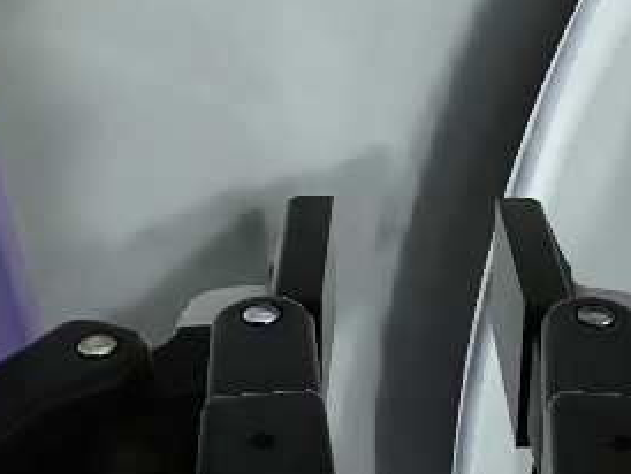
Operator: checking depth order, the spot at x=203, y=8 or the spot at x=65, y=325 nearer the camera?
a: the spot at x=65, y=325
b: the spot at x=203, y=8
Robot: a
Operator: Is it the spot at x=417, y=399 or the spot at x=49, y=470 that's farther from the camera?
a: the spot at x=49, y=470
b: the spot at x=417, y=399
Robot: b
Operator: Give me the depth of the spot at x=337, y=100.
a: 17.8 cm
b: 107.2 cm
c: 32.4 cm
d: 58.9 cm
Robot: a
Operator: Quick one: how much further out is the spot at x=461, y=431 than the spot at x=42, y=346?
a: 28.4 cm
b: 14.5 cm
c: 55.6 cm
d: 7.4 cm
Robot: d
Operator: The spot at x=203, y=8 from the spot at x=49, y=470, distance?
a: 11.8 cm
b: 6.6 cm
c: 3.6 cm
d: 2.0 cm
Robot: b
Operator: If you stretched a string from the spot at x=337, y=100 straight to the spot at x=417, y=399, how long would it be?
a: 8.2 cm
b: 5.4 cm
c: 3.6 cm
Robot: a
